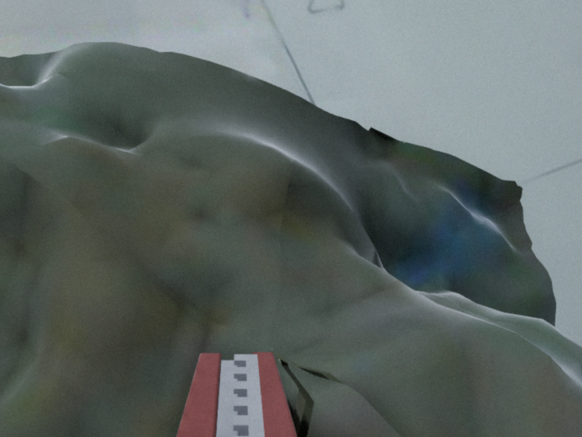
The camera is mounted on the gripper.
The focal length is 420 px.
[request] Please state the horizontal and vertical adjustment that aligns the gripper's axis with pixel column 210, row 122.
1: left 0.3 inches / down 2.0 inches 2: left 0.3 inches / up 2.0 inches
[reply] 2
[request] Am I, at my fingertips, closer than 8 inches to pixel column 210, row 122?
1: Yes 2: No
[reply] 1
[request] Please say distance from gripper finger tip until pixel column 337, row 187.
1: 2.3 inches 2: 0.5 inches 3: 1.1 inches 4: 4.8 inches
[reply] 4
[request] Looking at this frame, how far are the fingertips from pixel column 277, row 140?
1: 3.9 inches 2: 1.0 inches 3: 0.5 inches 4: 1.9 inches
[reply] 1
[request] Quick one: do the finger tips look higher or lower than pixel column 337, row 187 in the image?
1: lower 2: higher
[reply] 1
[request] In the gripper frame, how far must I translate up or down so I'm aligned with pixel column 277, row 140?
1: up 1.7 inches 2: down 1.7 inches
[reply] 1
